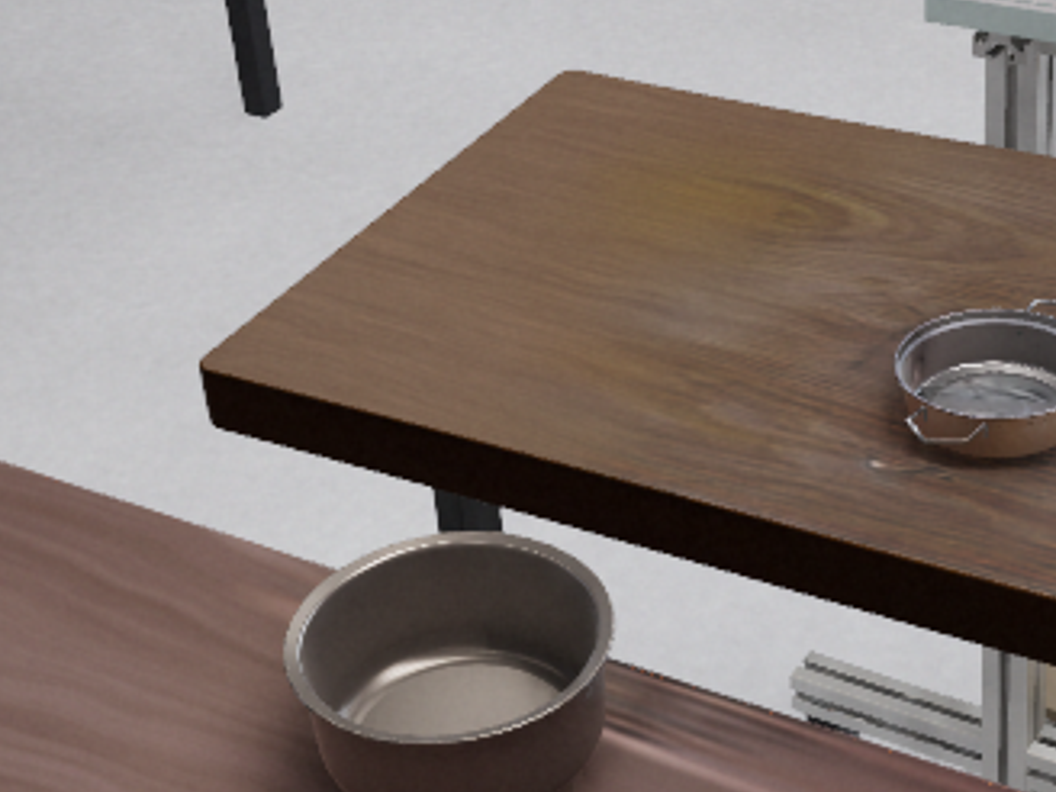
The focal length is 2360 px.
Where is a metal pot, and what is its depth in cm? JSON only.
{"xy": [381, 655], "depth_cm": 97.4}
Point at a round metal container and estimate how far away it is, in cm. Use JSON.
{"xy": [944, 378], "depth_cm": 120.7}
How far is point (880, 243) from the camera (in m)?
1.33
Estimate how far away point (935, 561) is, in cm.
108.4
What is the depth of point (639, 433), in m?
1.20
